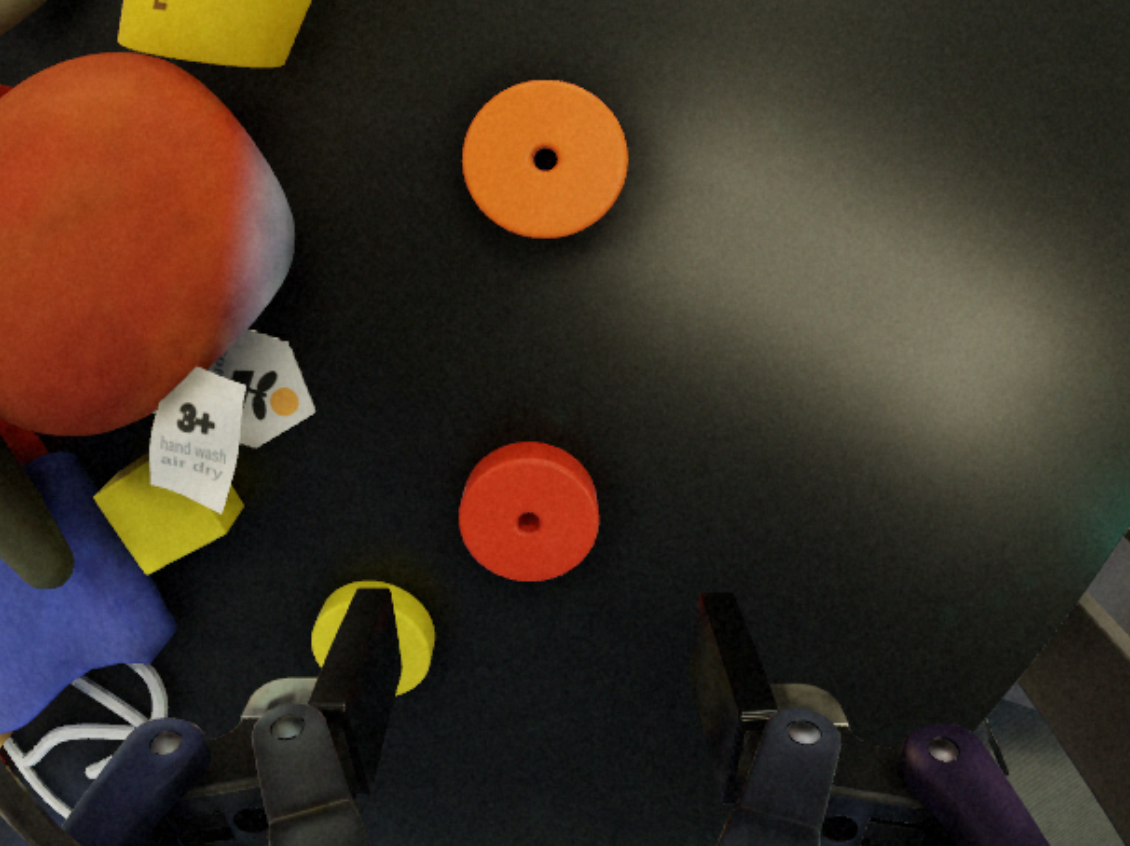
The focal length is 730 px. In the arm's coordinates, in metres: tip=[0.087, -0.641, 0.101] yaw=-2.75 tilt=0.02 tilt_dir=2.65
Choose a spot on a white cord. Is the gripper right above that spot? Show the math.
White cord: pixel (49, 742)
Going straight down, the gripper lands at: (546, 540)
Gap right in the picture ≈ -0.191 m
Gap up in the picture ≈ -0.091 m
Picture right, in the arm's axes = (cos(yaw), sin(yaw)) = (cos(-2.75), sin(-2.75)) = (-0.924, -0.382)
Picture up, in the arm's axes = (-sin(yaw), cos(yaw)) = (0.382, -0.924)
Move = gap right × picture right + gap up × picture up = -0.191 × (-0.924, -0.382) + (-0.091) × (0.382, -0.924) = (0.142, 0.157) m
New position = tip + move = (0.087, -0.641) + (0.142, 0.157) = (0.229, -0.484) m
Distance to move = √(0.142² + 0.157²) = 0.212 m
Lined up (within 0.02 m)? 0.212 ≥ 0.02, so no
